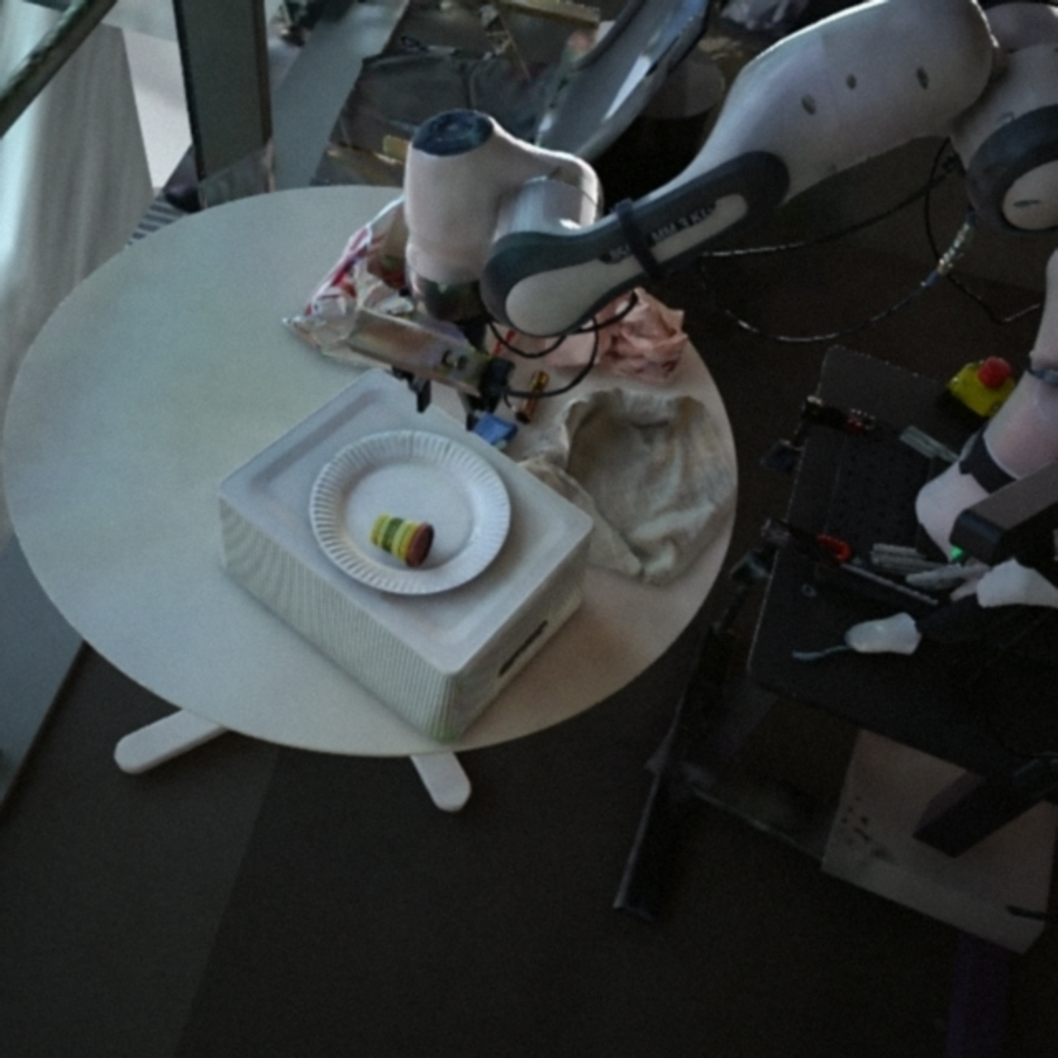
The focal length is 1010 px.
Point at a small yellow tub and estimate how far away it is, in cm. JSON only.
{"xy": [387, 529], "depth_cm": 108.3}
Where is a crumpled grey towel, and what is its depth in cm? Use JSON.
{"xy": [647, 506], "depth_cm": 138.9}
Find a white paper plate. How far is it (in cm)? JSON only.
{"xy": [428, 486], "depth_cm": 117.3}
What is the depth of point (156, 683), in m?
1.151
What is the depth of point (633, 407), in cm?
144.2
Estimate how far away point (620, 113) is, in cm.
195.6
